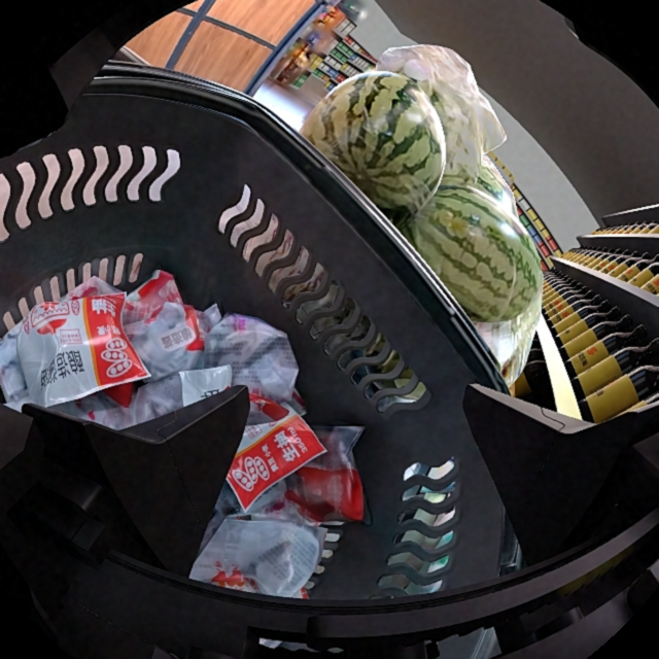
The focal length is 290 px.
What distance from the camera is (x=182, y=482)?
0.198 ft

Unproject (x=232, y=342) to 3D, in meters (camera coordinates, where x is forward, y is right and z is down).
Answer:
(0.263, -0.092, 0.012)

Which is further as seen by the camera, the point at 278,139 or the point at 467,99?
the point at 467,99

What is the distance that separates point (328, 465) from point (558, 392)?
559 millimetres

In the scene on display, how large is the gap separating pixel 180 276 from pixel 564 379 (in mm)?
812

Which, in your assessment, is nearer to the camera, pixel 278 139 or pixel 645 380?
pixel 278 139

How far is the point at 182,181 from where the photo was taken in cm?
24.0

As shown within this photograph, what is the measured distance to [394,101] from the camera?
0.282m

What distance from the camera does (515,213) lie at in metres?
0.484

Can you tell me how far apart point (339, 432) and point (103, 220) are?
339 millimetres

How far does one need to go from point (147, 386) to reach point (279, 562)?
0.681 feet

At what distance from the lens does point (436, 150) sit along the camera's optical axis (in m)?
0.326

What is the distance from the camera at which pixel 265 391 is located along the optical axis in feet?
0.903

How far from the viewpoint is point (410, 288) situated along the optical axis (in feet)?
0.764

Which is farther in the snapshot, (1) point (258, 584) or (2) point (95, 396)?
(2) point (95, 396)

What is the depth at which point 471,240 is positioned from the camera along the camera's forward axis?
401 millimetres

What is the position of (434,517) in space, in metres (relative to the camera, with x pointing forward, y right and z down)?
(0.445, 0.200, 0.360)
